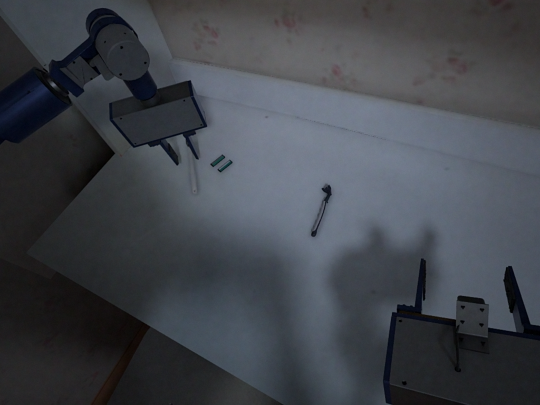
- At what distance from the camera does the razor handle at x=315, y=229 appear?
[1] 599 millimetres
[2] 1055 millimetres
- [1] 599 millimetres
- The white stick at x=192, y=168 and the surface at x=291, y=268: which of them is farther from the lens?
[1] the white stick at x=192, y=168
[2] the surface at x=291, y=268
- [1] the white stick at x=192, y=168
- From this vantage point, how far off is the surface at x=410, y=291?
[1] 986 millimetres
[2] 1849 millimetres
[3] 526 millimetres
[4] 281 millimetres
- [3] 526 millimetres
